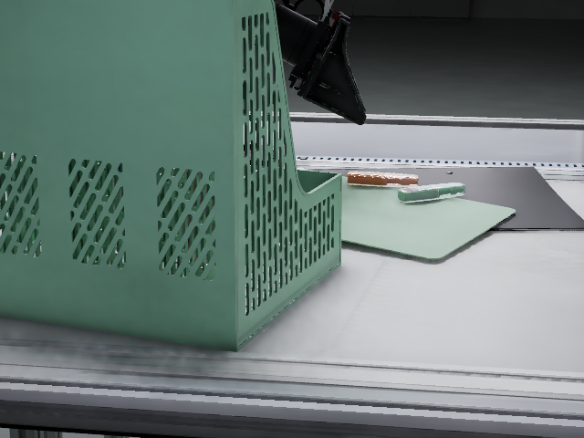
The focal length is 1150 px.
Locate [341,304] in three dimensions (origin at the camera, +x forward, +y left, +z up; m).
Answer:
(1.025, -0.044, -0.076)

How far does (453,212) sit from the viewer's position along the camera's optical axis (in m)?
1.302

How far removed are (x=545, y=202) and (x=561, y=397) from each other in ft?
1.834

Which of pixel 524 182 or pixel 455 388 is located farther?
pixel 524 182

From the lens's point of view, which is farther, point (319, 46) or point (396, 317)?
point (319, 46)

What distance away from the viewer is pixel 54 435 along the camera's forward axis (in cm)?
199.1

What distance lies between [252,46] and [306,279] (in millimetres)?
252

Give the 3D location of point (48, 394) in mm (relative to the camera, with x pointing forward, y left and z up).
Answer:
(843, 179, -129)

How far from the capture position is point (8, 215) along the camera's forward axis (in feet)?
3.793

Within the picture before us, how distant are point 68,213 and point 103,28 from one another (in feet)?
0.512

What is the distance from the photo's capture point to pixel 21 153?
94.0cm

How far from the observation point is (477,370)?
87.3cm

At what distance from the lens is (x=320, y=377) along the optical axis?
0.863 metres

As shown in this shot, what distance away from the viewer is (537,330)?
965 millimetres

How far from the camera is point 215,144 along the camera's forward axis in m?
0.873

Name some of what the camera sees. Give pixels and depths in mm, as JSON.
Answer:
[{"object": "orange highlighter pen", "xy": [379, 179], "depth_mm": 1386}, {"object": "green file rack", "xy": [182, 83], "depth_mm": 871}, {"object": "green clipboard folder", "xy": [412, 230], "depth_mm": 1233}, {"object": "green highlighter pen", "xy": [411, 196], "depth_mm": 1325}]

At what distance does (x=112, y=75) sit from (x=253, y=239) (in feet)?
0.561

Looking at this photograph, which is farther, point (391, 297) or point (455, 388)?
point (391, 297)
